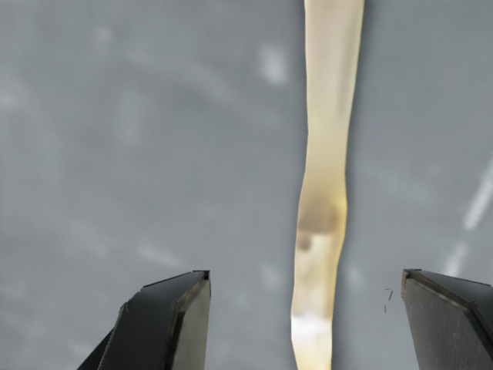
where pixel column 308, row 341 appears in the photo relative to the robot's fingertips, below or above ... Below.
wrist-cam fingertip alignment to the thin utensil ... Right 1cm, up 2cm.
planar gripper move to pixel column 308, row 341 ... Right 1cm, down 5cm.
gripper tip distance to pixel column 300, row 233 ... 5cm.
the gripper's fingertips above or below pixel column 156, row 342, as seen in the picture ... Above.
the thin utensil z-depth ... 14cm.
